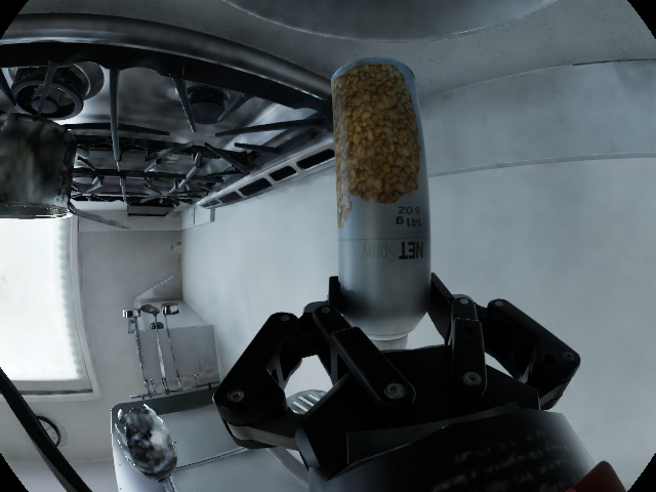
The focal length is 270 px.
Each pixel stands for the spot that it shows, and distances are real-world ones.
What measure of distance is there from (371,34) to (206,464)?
849 millimetres

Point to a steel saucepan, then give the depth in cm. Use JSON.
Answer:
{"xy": [41, 159], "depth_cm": 15.2}

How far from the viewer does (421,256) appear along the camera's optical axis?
13.4 centimetres

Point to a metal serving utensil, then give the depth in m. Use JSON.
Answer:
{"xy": [146, 434], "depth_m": 0.152}

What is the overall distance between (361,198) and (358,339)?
0.235 feet

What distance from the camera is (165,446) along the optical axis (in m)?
0.159

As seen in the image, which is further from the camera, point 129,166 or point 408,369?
point 129,166

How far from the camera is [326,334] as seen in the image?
4.11 inches

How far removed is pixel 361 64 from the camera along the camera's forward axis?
129 millimetres

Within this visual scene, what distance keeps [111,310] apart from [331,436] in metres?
1.666

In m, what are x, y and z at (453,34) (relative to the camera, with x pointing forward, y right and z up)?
(0.105, 0.071, 0.119)

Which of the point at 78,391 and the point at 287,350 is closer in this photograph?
the point at 287,350

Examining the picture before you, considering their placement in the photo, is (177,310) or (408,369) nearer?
(408,369)

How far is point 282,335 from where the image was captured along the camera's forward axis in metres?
0.104

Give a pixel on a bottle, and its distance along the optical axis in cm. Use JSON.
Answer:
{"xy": [363, 131], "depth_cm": 13.1}

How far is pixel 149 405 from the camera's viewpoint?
26.88 inches

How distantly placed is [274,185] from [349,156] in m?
0.389

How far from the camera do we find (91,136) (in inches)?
11.29

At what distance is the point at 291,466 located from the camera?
51.8cm

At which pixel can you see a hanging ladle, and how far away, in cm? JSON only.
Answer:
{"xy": [135, 311], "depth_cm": 68.5}

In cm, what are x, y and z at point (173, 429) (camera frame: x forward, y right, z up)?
(59.0, -47.6, -56.8)
